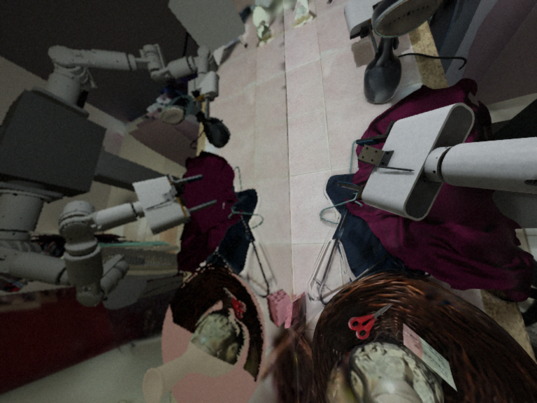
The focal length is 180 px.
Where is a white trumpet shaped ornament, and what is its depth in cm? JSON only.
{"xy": [301, 8], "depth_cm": 89.3}
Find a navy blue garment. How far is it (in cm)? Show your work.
Position in the image: (360, 248)
Edge pixels: (341, 244), (369, 227)
Size in pixels = sqrt((369 - 341)^2 + (244 - 227)^2) = 33 px
Physical size ≈ 10.1 cm
Depth = focal length * physical size / size in pixels = 180 * 10.1 / 33 = 55.1 cm
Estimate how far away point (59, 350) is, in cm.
13.0
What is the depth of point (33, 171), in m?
0.129
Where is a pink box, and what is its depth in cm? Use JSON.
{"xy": [294, 307], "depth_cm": 48.9}
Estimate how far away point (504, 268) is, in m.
0.396
